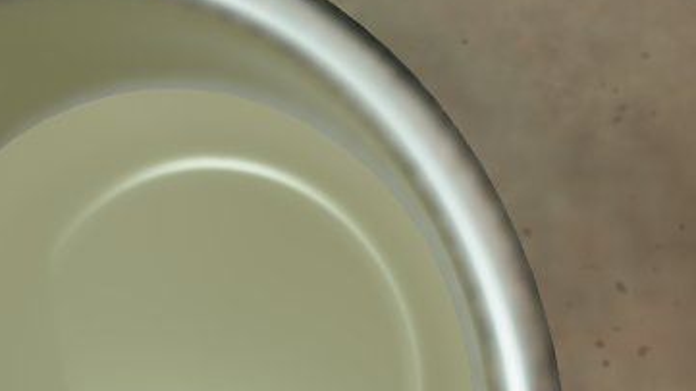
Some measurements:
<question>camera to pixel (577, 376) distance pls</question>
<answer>254mm</answer>
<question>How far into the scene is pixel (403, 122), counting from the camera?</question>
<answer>176mm</answer>
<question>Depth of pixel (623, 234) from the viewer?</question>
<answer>253mm</answer>
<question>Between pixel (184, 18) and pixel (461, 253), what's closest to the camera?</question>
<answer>pixel (461, 253)</answer>
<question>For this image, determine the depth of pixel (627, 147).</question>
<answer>254mm</answer>
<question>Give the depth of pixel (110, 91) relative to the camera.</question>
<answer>270mm</answer>
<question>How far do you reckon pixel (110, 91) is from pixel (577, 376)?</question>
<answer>176mm</answer>
